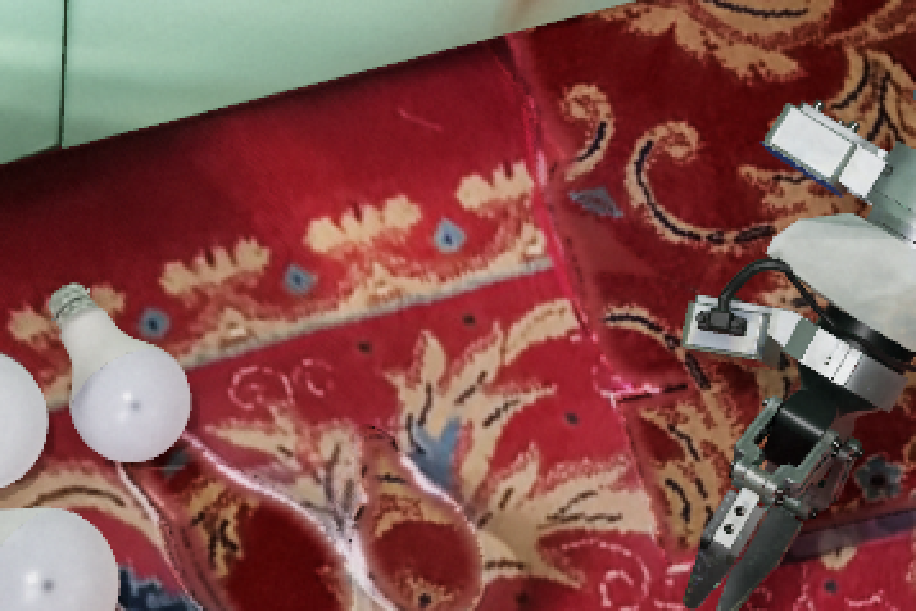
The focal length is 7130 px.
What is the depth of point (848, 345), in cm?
342.6
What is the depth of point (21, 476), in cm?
354.8
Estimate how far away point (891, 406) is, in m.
3.45
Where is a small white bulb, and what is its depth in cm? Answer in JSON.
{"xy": [109, 381], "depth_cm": 353.0}
